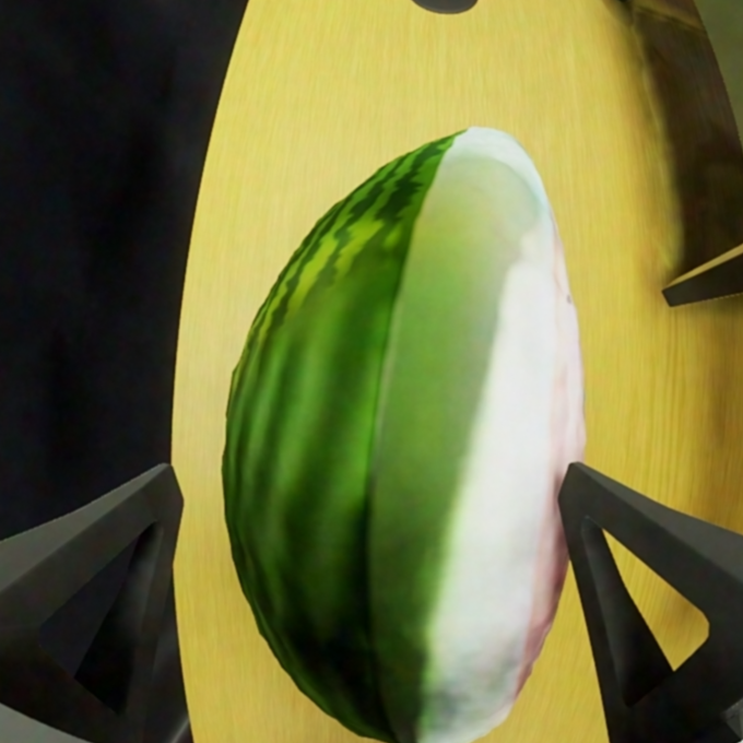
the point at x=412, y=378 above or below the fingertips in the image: above
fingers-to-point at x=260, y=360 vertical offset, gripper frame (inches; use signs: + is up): 0.3
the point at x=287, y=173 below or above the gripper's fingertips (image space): above
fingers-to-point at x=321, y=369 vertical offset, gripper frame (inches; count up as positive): 0.7
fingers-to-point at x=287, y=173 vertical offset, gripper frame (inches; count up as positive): 2.2
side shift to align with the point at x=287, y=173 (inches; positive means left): 2.1
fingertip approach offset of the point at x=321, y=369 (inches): 1.1
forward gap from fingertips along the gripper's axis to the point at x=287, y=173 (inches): 8.6
